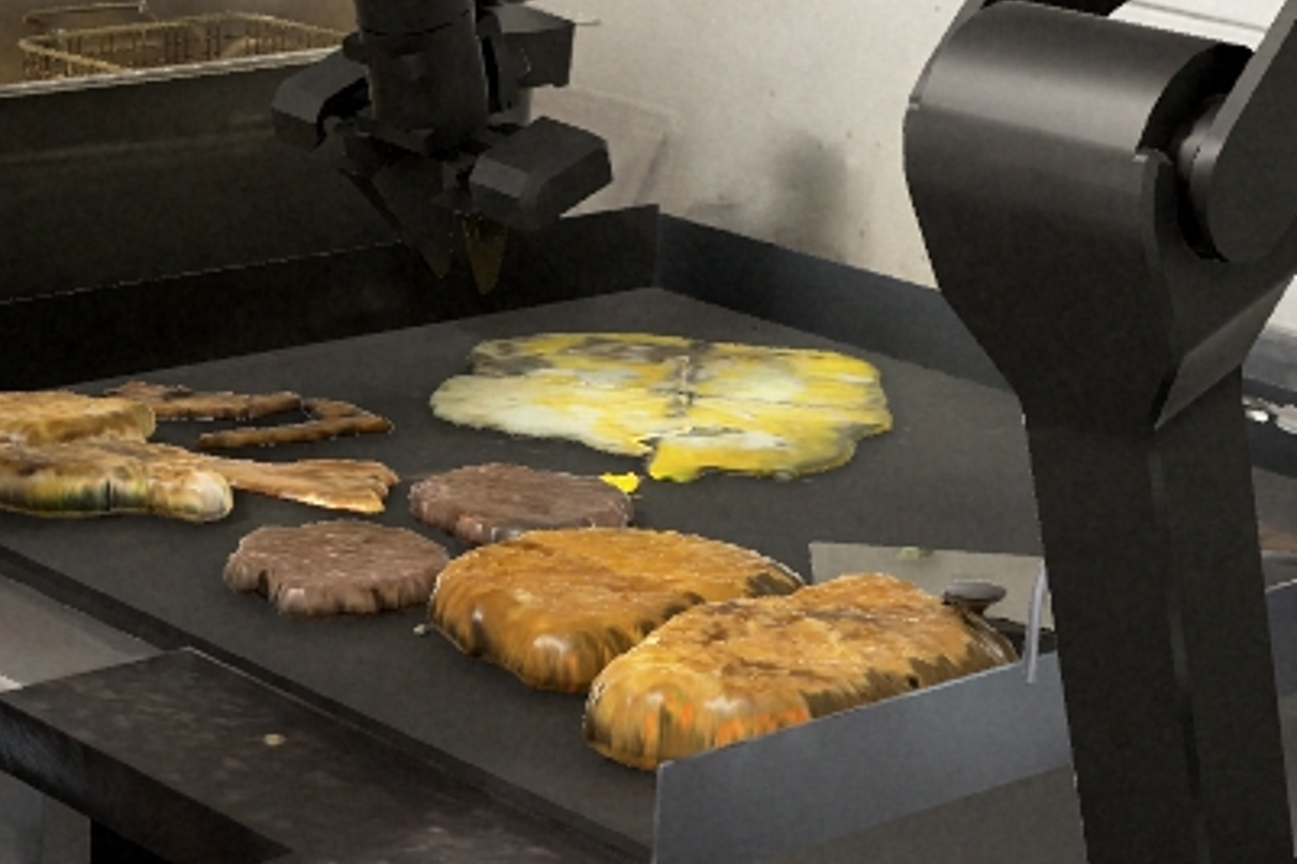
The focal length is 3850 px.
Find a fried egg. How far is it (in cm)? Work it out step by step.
Location: (574, 351)
Edge pixels: (475, 346), (685, 365)
Apparent size = sqrt((685 - 475)^2 + (365 - 346)^2) = 211 px
Real size: about 11.0 cm
Depth = focal length * real size / apparent size = 3850 * 11.0 / 211 = 200.7 cm
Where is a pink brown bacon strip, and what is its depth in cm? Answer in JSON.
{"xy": [350, 493], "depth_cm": 175.0}
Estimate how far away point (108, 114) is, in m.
1.92
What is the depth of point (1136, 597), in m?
0.89
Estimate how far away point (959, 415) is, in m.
1.94
